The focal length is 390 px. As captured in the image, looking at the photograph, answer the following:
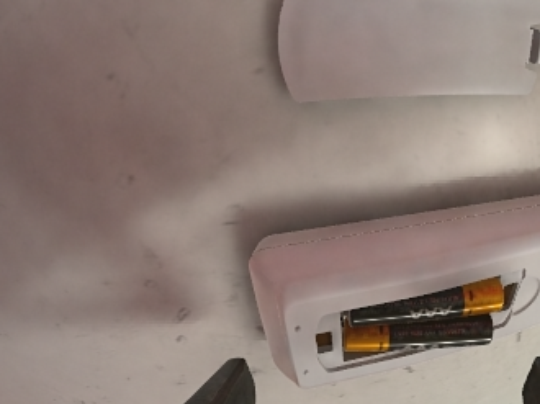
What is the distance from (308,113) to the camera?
0.087m

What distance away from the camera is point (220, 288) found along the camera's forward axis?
113 millimetres

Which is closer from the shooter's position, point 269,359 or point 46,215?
point 46,215

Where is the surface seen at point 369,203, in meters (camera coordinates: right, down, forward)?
(0.026, 0.000, 0.101)

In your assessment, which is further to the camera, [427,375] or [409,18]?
[427,375]

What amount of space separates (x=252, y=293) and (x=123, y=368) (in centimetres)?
6.3

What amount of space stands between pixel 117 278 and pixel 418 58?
9.8 centimetres

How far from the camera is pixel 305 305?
3.46 inches

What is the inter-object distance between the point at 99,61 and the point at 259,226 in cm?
5.7

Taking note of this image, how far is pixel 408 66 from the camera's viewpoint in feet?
0.252

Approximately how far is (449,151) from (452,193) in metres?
0.014

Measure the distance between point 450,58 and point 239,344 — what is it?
0.351ft

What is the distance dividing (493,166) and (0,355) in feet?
0.620

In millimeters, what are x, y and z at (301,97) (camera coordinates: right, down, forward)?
(6, -22, 81)

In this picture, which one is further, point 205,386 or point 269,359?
point 269,359

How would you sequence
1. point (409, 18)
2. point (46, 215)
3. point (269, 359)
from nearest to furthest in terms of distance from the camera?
point (409, 18)
point (46, 215)
point (269, 359)

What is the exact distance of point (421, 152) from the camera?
0.094 m

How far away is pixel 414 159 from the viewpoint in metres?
0.094

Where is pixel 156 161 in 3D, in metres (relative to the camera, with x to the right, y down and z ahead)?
(-0.027, -0.010, 0.091)

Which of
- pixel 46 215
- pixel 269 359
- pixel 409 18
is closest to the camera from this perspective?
pixel 409 18

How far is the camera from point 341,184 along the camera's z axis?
0.097 meters

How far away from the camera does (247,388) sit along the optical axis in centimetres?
9.7

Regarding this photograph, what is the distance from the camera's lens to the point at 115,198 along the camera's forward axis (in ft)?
0.313
